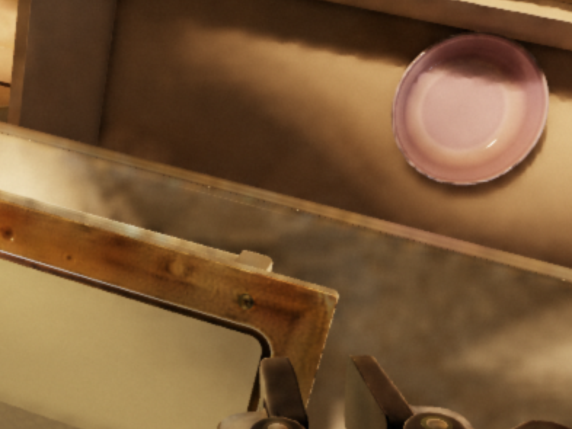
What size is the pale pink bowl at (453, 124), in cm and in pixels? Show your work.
Actual size ≈ 11.6 cm
Edge pixels: (391, 108), (548, 108)
Size in the image = 548 - 391 = 157 px
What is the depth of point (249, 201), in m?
0.373
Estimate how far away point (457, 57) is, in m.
0.516
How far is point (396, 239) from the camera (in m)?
0.359
